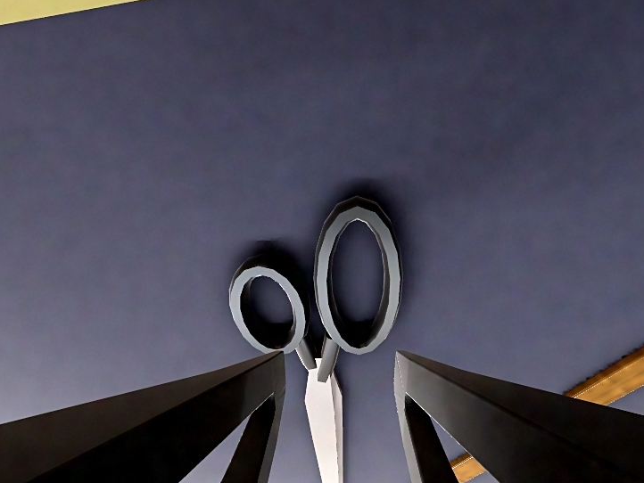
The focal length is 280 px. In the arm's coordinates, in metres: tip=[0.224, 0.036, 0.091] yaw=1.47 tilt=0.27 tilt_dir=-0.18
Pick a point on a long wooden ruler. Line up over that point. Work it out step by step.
Long wooden ruler: pixel (607, 385)
Going straight down, the gripper lands at: (342, 285)
Gap right in the image ≈ 0.151 m
Gap up in the image ≈ -0.062 m
Image right, in the arm's axes = (cos(yaw), sin(yaw)) = (cos(1.47), sin(1.47)) = (0.101, 0.995)
Image up, in the arm's axes = (-sin(yaw), cos(yaw)) = (-0.995, 0.101)
Move = gap right × image right + gap up × image up = 0.151 × (0.101, 0.995) + (-0.062) × (-0.995, 0.101) = (0.077, 0.144) m
Goal = tip + move = (0.224, 0.036) + (0.077, 0.144) = (0.301, 0.180) m
Length of the move = √(0.077² + 0.144²) = 0.163 m
Lined up before the move (within 0.02 m)? 0.163 ≥ 0.02, so no
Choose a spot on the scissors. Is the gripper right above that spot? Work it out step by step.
Scissors: pixel (326, 438)
Going straight down, the gripper lands at: (342, 285)
Gap right in the image ≈ -0.010 m
Gap up in the image ≈ -0.116 m
Image right, in the arm's axes = (cos(yaw), sin(yaw)) = (cos(1.47), sin(1.47)) = (0.101, 0.995)
Image up, in the arm's axes = (-sin(yaw), cos(yaw)) = (-0.995, 0.101)
Move = gap right × image right + gap up × image up = -0.010 × (0.101, 0.995) + (-0.116) × (-0.995, 0.101) = (0.114, -0.022) m
Goal = tip + move = (0.224, 0.036) + (0.114, -0.022) = (0.338, 0.014) m
Length of the move = √(0.114² + (-0.022)²) = 0.116 m
Lined up (within 0.02 m)? 0.116 ≥ 0.02, so no
